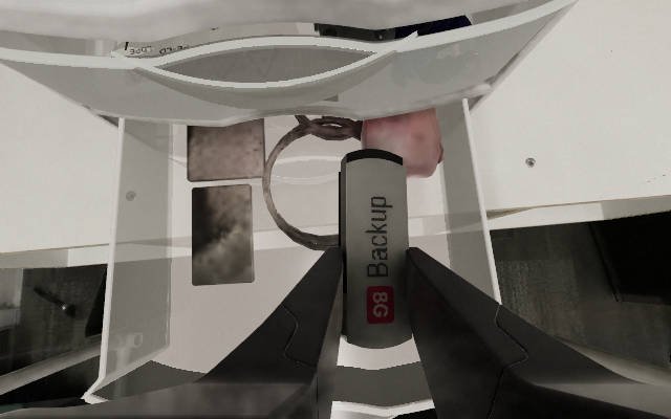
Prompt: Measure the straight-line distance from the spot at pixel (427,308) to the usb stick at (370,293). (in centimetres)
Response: 1.8 cm

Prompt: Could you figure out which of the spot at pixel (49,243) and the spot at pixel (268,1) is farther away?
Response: the spot at pixel (49,243)

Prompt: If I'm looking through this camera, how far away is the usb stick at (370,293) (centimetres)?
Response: 9.0 cm

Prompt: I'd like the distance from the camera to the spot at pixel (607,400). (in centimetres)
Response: 3.4 cm

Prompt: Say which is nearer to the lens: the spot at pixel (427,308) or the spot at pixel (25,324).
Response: the spot at pixel (427,308)

